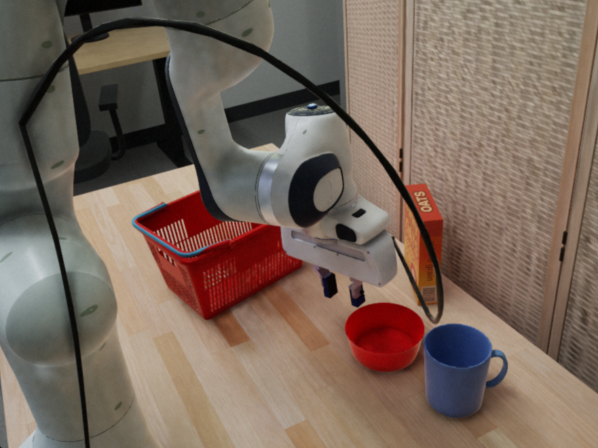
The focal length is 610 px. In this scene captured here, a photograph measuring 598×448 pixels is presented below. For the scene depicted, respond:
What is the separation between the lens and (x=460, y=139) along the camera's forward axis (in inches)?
39.58

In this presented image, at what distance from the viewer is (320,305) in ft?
3.54

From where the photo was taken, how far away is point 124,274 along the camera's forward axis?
121.5 centimetres

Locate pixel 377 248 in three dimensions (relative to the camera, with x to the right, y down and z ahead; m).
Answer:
(0.107, 0.034, 0.840)

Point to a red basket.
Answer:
[250,269]

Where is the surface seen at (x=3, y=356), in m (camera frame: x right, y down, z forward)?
(-0.499, 0.223, 1.031)

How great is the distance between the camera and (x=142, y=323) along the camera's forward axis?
107.7 centimetres

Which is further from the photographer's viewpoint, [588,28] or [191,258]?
[191,258]

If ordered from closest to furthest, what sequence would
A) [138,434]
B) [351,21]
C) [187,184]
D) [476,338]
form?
1. [138,434]
2. [476,338]
3. [351,21]
4. [187,184]

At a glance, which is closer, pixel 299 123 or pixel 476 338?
pixel 299 123

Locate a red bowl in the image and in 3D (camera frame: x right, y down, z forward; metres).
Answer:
[371, 339], at (0.117, 0.187, 0.990)

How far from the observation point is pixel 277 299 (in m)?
1.11

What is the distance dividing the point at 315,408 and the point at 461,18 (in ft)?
2.01

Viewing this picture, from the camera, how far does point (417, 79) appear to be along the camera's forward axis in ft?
3.46

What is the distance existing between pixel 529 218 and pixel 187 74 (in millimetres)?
560

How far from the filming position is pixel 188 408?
89.7cm

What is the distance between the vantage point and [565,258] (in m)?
0.88

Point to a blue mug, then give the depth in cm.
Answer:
(449, 372), 79.4 cm

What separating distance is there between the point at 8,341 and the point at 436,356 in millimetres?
580

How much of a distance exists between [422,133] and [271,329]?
43.3 cm
